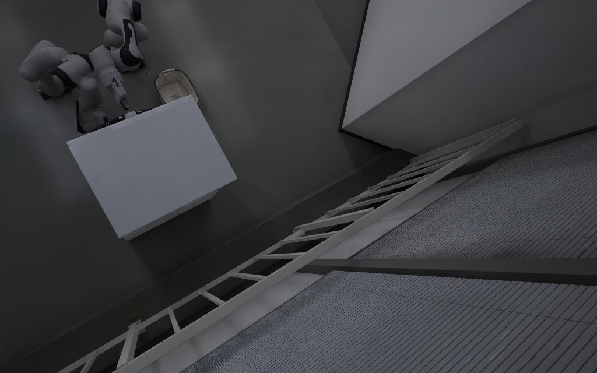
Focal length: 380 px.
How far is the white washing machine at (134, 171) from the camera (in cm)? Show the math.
Physical size ≈ 59.9 cm
Edges: (93, 193), (212, 132)
Size in pixels = sqrt((212 - 93)^2 + (193 - 132)^2) = 134 px
Distance from the camera = focal length * physical size / size in pixels = 380 * 59.9 / 134 = 169.9 cm
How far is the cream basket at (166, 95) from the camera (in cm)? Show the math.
Physical size ≈ 25.4 cm
Edges: (155, 86), (194, 86)
Size in pixels = 194 - 155 = 39 px
Distance from the camera = focal length * physical size / size in pixels = 380 * 25.4 / 39 = 247.5 cm
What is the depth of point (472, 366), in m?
0.80
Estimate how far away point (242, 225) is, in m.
2.75
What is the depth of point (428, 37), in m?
2.27
